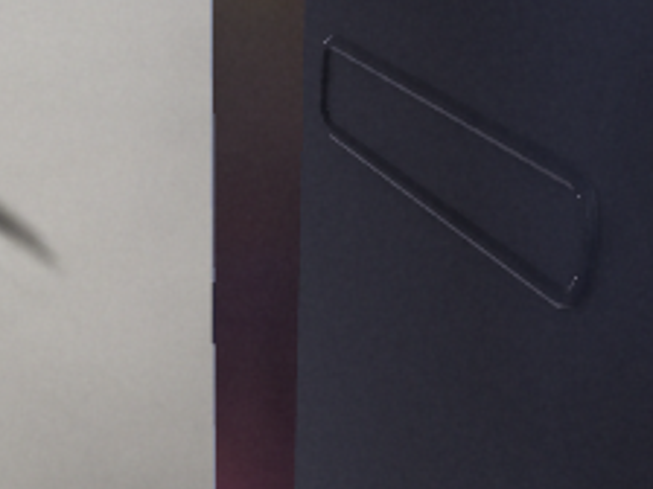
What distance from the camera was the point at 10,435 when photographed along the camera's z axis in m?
0.16

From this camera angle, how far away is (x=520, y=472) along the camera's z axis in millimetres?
98

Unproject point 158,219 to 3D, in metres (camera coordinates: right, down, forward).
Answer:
(-0.022, -0.003, 0.157)

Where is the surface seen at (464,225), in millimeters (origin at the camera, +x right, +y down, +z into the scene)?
(12, -2, 102)

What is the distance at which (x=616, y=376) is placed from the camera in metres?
0.08

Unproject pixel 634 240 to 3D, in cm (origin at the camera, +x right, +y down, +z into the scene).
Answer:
(2.0, 0.0, 8.1)

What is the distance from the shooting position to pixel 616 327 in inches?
3.28

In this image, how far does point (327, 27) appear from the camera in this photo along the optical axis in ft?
0.42

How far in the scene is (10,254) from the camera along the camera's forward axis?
0.16m

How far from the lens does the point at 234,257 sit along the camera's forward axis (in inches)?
2.51

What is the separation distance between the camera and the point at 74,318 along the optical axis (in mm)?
159

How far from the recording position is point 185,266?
159mm
